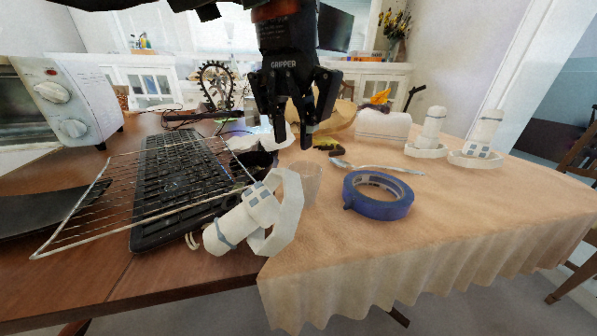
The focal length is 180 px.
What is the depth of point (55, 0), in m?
0.123
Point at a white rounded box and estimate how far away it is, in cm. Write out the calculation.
Position in the image: (383, 122)
Endpoints: (380, 145), (386, 104)
Span in the image = sqrt((386 - 380)**2 + (145 - 104)**2) = 41 px
Physical span ~ 11.2 cm
Distance = focal length * physical span / span in the image = 180 * 11.2 / 41 = 49.2 cm
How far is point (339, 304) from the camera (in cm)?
24.7
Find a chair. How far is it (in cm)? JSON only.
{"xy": [581, 274], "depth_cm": 75.3}
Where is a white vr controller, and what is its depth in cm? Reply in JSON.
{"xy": [249, 223], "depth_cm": 19.1}
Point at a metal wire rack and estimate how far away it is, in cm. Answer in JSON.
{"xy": [34, 254], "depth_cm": 15.7}
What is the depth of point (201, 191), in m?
0.273
